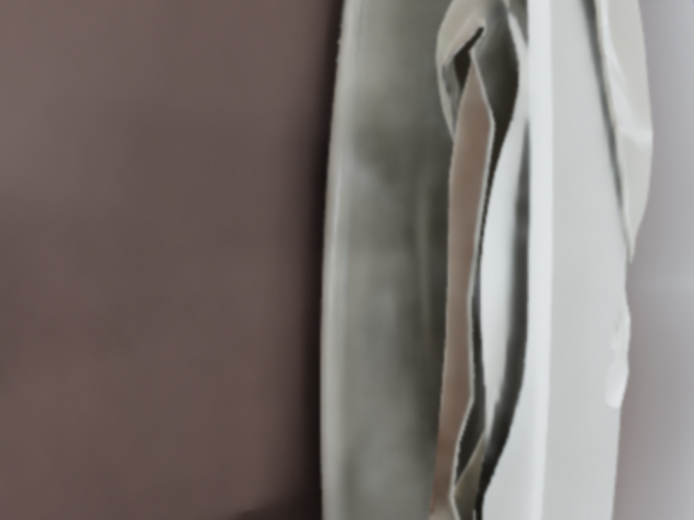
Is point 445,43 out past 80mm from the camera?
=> Yes
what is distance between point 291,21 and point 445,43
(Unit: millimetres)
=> 42mm
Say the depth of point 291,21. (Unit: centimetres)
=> 14.1cm
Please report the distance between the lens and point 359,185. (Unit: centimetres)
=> 14.3cm
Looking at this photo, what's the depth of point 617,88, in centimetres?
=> 25.9cm
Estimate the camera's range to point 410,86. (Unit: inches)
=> 6.3in
